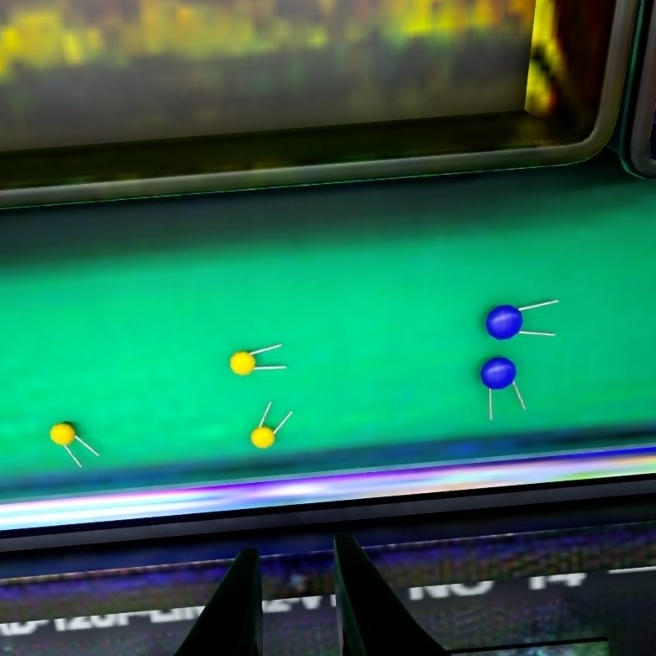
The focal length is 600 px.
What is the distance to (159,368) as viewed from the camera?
0.380 feet

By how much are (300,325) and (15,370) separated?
57mm

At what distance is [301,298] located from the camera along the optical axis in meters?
0.112

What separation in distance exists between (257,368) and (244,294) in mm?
15

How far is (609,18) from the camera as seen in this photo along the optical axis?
3.07 inches

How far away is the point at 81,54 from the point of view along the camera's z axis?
0.089 metres

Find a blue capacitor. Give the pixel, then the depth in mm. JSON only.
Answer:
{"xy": [491, 369], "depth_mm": 117}

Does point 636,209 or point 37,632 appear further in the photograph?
point 37,632

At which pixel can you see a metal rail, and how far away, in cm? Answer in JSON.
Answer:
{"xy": [629, 453], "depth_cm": 13.0}

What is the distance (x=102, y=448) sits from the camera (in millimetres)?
122

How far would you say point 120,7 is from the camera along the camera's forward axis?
0.286 feet

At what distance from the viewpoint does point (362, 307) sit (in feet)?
0.374

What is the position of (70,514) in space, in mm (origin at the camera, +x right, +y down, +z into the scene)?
(-55, 40, 125)

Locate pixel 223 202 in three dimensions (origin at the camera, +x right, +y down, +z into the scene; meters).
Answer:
(-0.018, -0.022, 0.104)

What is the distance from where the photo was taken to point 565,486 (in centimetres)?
13.2

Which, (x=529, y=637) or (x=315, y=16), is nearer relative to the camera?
(x=315, y=16)

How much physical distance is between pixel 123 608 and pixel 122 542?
1.4 centimetres

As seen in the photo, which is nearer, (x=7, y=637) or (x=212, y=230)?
(x=212, y=230)

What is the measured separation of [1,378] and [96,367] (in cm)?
1.9
